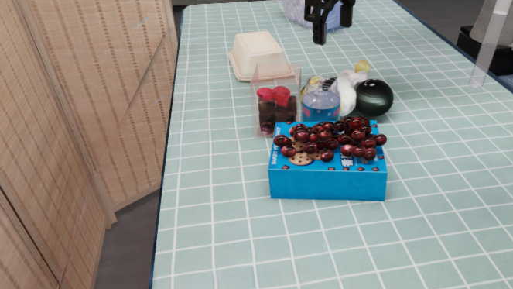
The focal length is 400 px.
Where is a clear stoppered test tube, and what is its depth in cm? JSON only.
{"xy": [480, 68], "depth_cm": 52.2}
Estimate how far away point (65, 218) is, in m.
1.165
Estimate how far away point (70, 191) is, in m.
1.235
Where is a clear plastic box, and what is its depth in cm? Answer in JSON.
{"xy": [272, 91], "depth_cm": 64.0}
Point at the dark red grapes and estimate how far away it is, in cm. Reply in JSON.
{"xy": [358, 129], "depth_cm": 55.5}
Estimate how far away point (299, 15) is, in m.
1.139
